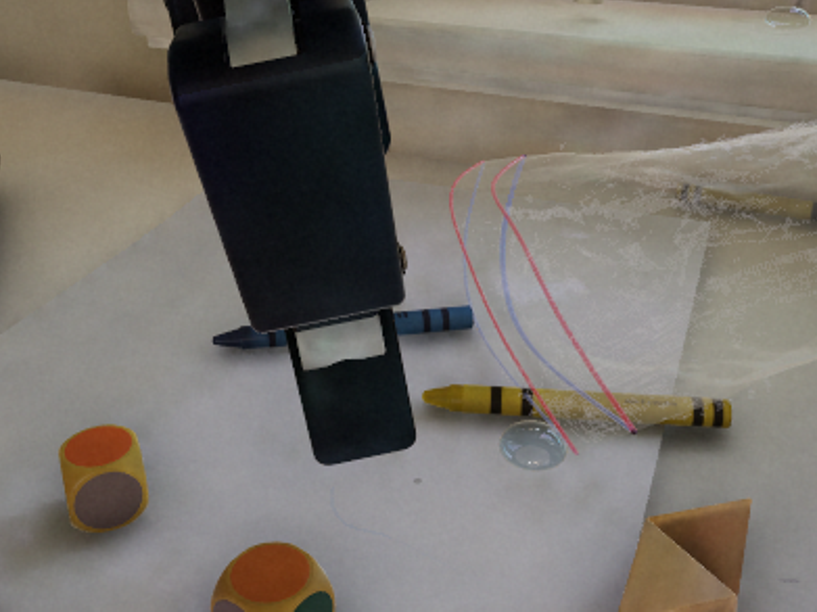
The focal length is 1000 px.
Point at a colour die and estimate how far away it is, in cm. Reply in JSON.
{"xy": [99, 462], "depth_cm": 24.2}
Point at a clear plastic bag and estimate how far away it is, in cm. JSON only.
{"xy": [795, 216], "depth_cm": 27.1}
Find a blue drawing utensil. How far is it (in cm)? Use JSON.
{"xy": [431, 322], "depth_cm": 32.9}
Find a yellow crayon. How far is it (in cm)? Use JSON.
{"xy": [504, 404], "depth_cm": 28.5}
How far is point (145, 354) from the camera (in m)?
0.325
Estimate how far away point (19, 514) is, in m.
0.253
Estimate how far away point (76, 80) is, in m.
0.624
